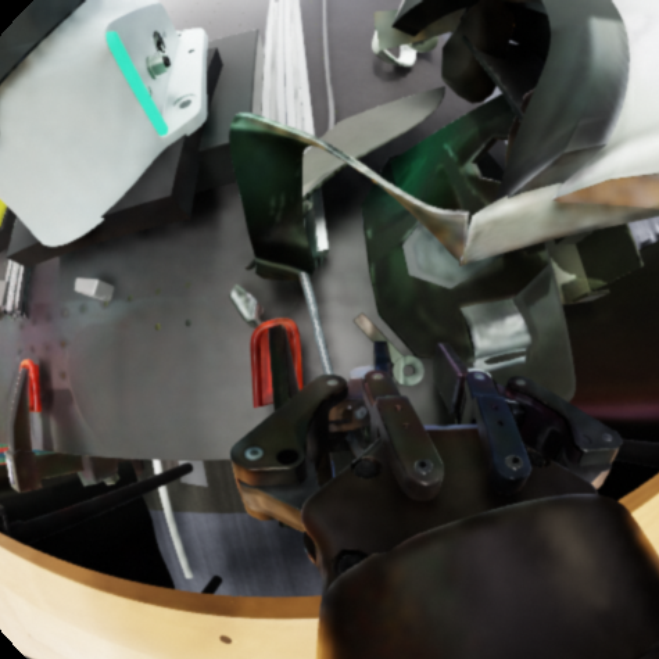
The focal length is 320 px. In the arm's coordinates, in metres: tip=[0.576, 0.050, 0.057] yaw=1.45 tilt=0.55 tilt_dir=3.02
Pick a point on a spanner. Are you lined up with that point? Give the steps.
Spanner: at (372, 333)
Where the gripper would land: (406, 359)
Error right in the picture ≈ -0.020 m
Error up in the picture ≈ 0.015 m
Picture right, in the arm's axes = (cos(yaw), sin(yaw)) = (cos(1.45), sin(1.45)) = (0.121, 0.993)
Picture up, in the arm's axes = (-sin(yaw), cos(yaw)) = (-0.993, 0.121)
Move = error right × picture right + error up × picture up = -0.020 × (0.121, 0.993) + 0.015 × (-0.993, 0.121) = (-0.017, -0.018) m
Target = tip + move = (0.576, 0.050) + (-0.017, -0.018) = (0.559, 0.032) m
Length of the move = √((-0.017)² + (-0.018)²) = 0.025 m
Lined up (within 0.02 m)? 0.025 ≥ 0.02, so no
